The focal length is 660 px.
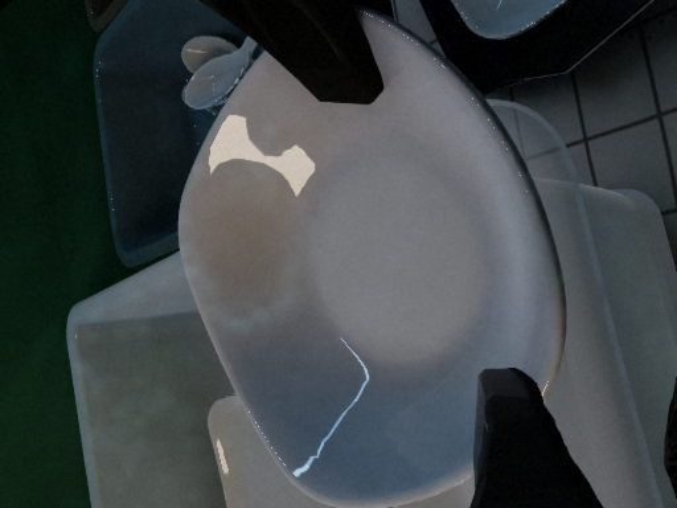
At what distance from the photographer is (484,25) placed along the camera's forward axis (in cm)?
36.9

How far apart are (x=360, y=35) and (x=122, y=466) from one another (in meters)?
0.539

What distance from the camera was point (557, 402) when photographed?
0.214 metres

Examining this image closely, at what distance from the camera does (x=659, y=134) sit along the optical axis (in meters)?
0.331

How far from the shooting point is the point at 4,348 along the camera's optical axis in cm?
60.9

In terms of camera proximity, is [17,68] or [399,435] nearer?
[399,435]

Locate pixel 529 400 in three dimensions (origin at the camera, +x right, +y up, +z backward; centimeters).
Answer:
(2.7, -2.1, -9.4)

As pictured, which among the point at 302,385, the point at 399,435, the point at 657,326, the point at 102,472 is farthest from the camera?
the point at 102,472

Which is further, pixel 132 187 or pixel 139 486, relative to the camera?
pixel 132 187

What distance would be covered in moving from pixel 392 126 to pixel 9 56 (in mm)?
599

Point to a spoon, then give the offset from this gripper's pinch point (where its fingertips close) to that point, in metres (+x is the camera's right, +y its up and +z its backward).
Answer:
[202,95], offset (-0.173, 0.174, -0.504)

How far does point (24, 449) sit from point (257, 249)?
49.5 centimetres

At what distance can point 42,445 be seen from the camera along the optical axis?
0.616 m

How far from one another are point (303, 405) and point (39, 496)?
1.662ft

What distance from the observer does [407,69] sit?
159mm

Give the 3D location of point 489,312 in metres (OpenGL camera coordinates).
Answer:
(0.040, -0.016, -0.176)

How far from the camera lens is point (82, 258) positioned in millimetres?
666

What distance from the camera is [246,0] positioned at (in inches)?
6.41
